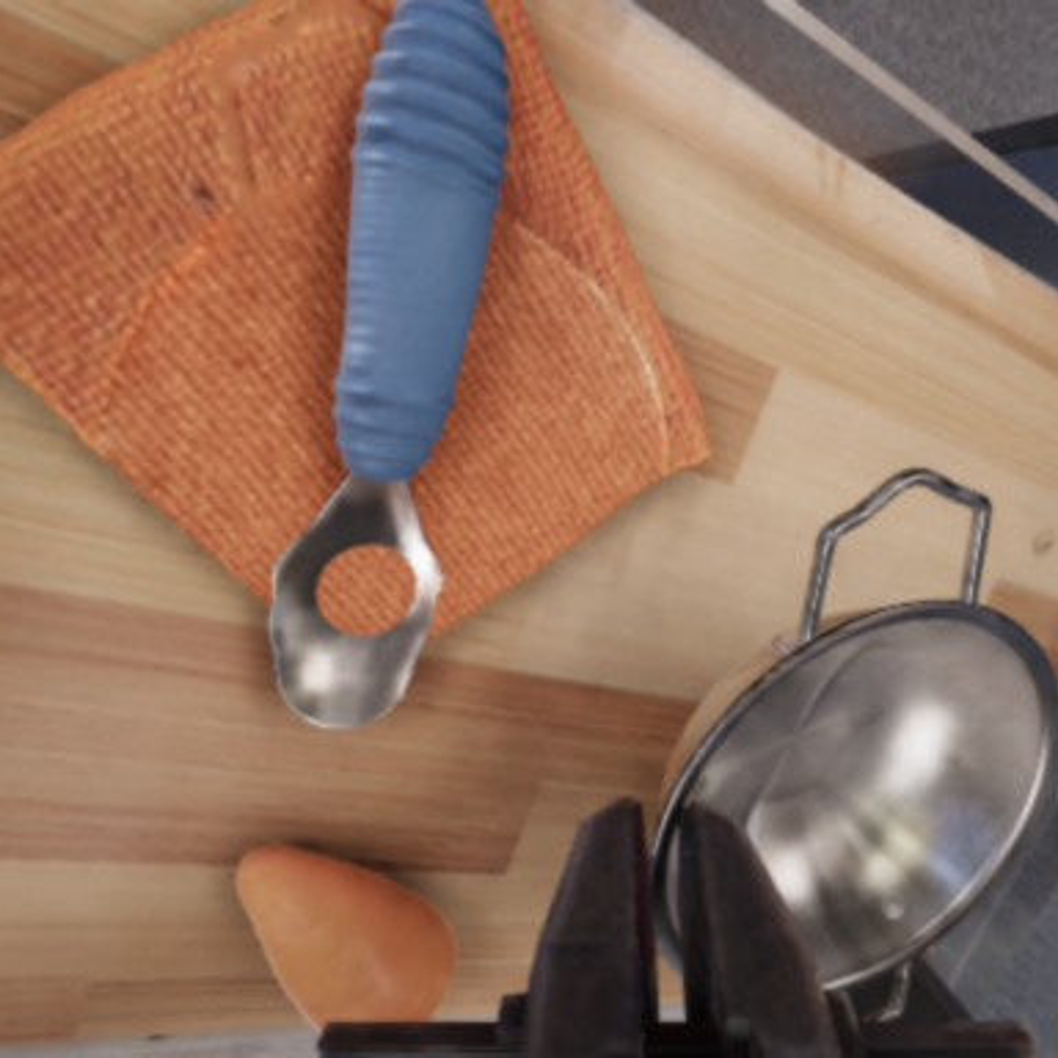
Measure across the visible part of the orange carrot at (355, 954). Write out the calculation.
Physical size ≈ 4.5 cm
Endpoints: (251, 920), (449, 986)
Size in pixels = √((449 − 251)² + (986 − 920)²) = 209 px
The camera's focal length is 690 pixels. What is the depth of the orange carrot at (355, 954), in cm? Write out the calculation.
Depth = focal length × physical size / size in pixels = 690 × 4.5 / 209 = 14.9 cm
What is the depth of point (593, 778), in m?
0.189
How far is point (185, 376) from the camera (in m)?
0.117
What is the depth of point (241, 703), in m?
0.148
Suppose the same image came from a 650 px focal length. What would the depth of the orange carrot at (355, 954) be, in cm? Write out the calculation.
Depth = focal length × physical size / size in pixels = 650 × 4.5 / 209 = 14.0 cm
